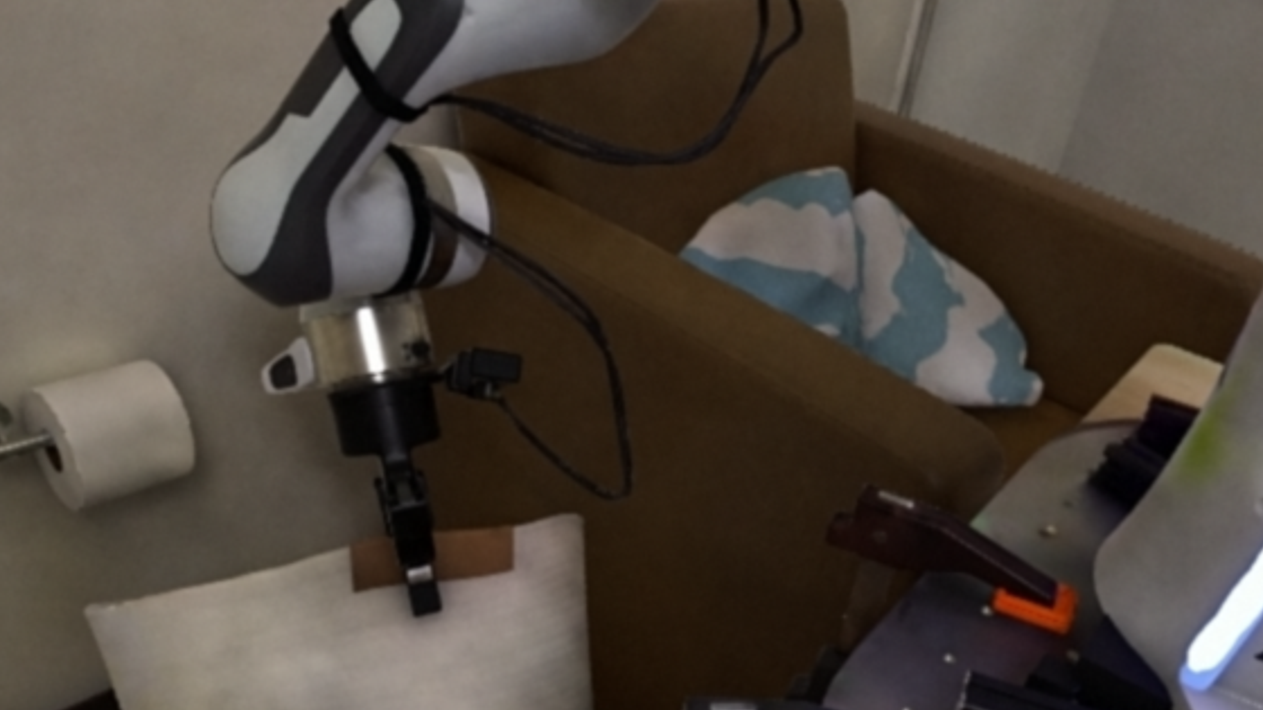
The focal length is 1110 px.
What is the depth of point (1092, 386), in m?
1.428
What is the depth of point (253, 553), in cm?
133.3
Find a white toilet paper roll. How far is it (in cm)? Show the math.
Position in the image: (122, 411)
Endpoints: (36, 455), (184, 406)
Apparent size = √((184 - 36)² + (455 - 406)²) = 156 px
Real size ≈ 14.7 cm
Depth = focal length · real size / apparent size = 1110 · 14.7 / 156 = 104.6 cm
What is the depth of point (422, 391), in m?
0.814
